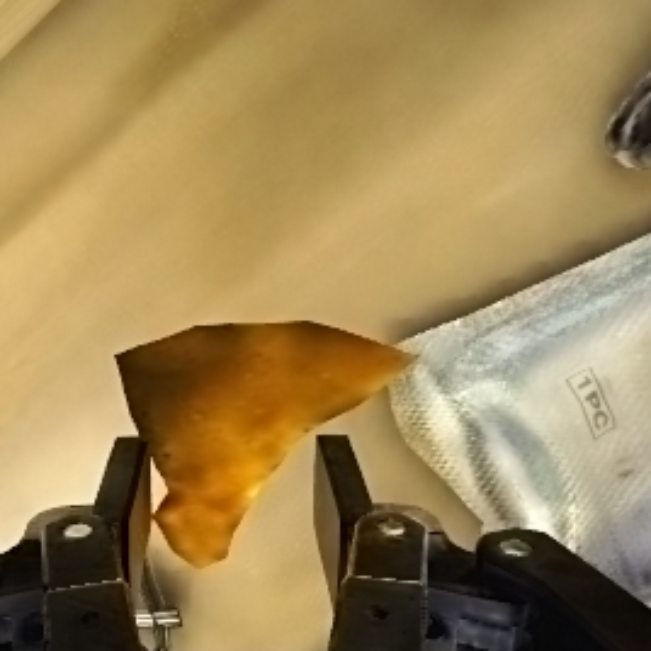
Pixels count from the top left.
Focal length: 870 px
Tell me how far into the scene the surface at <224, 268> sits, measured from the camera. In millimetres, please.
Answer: 260 millimetres
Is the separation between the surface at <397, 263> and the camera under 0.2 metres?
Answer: No
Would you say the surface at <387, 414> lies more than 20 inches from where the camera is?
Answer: No
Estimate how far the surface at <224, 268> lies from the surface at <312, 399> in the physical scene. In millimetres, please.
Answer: 106 millimetres
